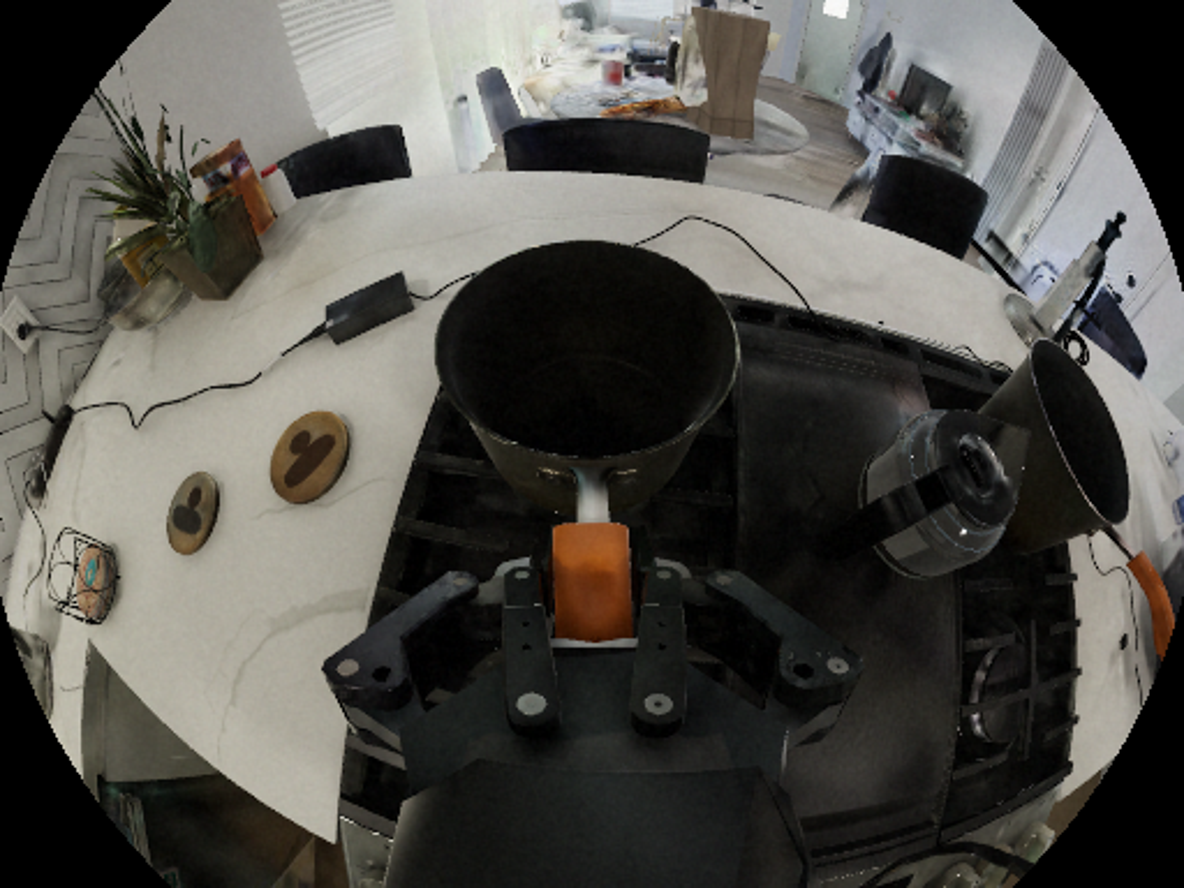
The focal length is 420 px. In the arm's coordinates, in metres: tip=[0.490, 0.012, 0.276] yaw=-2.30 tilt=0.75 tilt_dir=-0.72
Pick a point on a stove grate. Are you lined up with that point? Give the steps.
Stove grate: at (428, 456)
Going straight down, the gripper lands at: (594, 598)
Gap right in the picture ≈ -0.134 m
Gap up in the picture ≈ 0.099 m
Picture right, in the arm's axes = (cos(yaw), sin(yaw)) = (cos(-2.30), sin(-2.30)) = (-0.666, -0.746)
Picture up, in the arm's axes = (-sin(yaw), cos(yaw)) = (0.746, -0.666)
Move = gap right · picture right + gap up · picture up = -0.134 · (-0.666, -0.746) + 0.099 · (0.746, -0.666) = (0.163, 0.034) m
Goal = tip + move = (0.490, 0.012) + (0.163, 0.034) = (0.653, 0.046) m
Length of the move = √(0.163² + 0.034²) = 0.167 m
Lined up (within 0.02 m)? 0.167 ≥ 0.02, so no
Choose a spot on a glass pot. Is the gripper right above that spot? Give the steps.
Glass pot: at (909, 502)
Going straight down, the gripper lands at: (594, 598)
Gap right in the picture ≈ 0.189 m
Gap up in the picture ≈ 0.017 m
Picture right, in the arm's axes = (cos(yaw), sin(yaw)) = (cos(-2.30), sin(-2.30)) = (-0.666, -0.746)
Picture up, in the arm's axes = (-sin(yaw), cos(yaw)) = (0.746, -0.666)
Move = gap right · picture right + gap up · picture up = 0.189 · (-0.666, -0.746) + 0.017 · (0.746, -0.666) = (-0.113, -0.152) m
Goal = tip + move = (0.490, 0.012) + (-0.113, -0.152) = (0.377, -0.140) m
Length of the move = √((-0.113)² + (-0.152)²) = 0.189 m
Lined up (within 0.02 m)? 0.189 ≥ 0.02, so no
